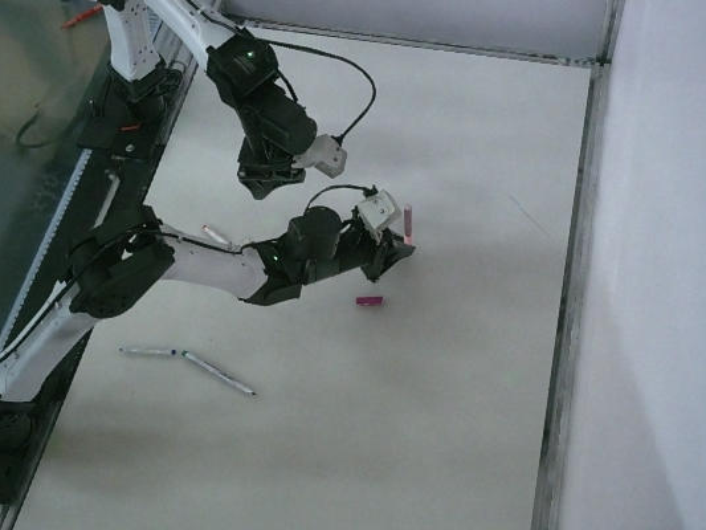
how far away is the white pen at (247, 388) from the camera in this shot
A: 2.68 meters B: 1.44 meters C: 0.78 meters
B
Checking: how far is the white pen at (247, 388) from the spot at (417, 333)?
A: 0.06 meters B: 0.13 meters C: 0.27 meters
C
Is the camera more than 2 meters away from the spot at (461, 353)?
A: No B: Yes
A
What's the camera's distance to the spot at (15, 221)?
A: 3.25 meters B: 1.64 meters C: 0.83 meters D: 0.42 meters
B
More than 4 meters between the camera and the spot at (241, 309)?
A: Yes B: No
B
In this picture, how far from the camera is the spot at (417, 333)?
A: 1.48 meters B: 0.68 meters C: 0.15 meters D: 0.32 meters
A
